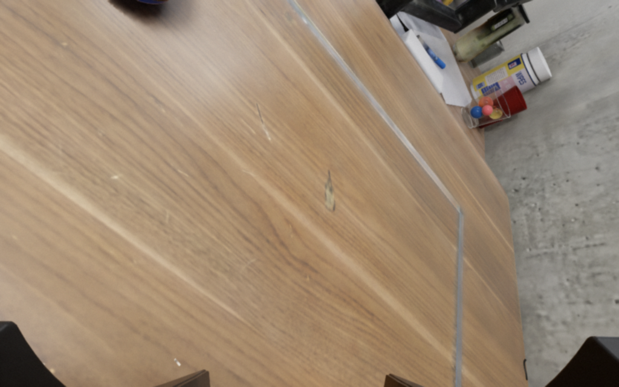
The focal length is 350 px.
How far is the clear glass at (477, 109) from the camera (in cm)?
101.2
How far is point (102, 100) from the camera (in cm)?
23.3
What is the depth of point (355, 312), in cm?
33.8
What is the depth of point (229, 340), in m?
0.240
